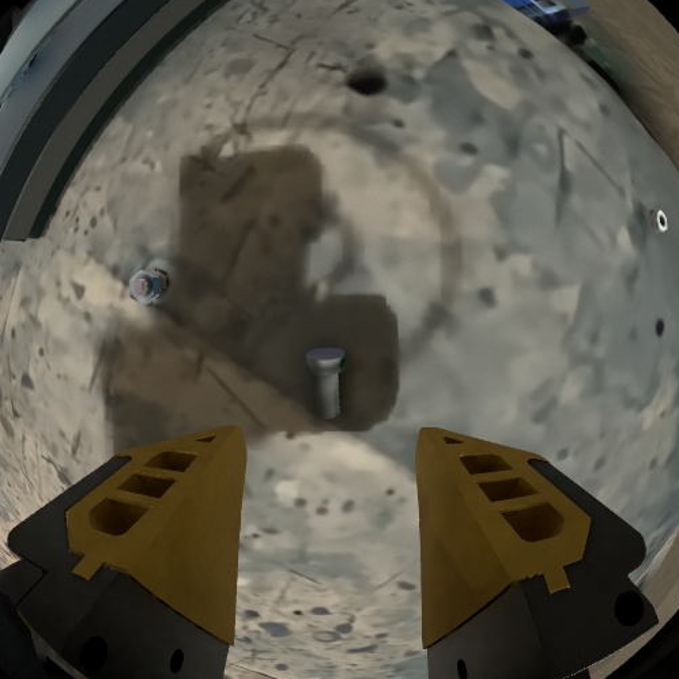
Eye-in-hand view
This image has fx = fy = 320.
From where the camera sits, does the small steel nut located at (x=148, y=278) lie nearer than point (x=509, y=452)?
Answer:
No
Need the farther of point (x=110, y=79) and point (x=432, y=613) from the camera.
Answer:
point (x=110, y=79)
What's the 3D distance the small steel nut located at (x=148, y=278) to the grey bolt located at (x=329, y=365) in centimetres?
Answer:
10.3
